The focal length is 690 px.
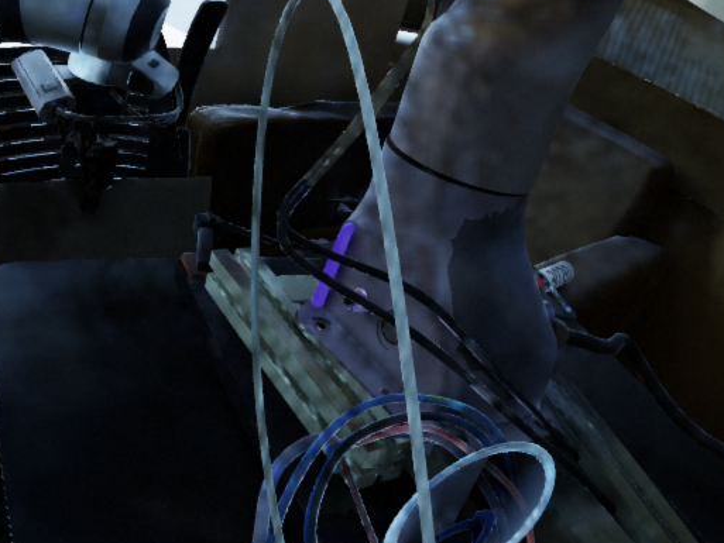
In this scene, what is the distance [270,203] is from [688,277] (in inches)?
36.38

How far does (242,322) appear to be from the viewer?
1.692ft

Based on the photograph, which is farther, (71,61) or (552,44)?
(71,61)

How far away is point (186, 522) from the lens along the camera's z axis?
14.81 inches

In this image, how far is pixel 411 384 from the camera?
0.195m

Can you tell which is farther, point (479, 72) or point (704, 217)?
point (704, 217)

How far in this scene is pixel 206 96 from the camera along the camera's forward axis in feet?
4.591

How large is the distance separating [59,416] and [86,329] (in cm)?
10.2

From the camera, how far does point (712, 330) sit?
1388 millimetres

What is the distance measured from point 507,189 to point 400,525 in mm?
247

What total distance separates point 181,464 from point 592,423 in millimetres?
290

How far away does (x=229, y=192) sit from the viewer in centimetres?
127.8

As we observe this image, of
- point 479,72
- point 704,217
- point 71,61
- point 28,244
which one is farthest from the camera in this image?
point 704,217

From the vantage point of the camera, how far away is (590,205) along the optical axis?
4.426 ft

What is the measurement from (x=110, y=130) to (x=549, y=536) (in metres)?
0.968

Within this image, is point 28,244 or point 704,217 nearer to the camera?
point 28,244

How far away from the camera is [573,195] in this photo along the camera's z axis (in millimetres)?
1368

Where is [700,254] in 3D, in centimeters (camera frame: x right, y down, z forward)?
(74.6, -5.0, 138.9)

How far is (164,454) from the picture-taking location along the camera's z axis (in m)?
0.418

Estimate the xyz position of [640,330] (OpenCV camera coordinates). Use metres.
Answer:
(0.655, 0.131, 1.518)

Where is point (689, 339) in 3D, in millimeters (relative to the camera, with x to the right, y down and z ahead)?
(744, 143, 1429)

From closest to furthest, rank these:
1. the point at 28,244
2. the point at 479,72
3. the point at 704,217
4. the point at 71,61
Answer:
the point at 479,72 → the point at 71,61 → the point at 28,244 → the point at 704,217

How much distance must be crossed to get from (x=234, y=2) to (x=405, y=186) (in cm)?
104.2
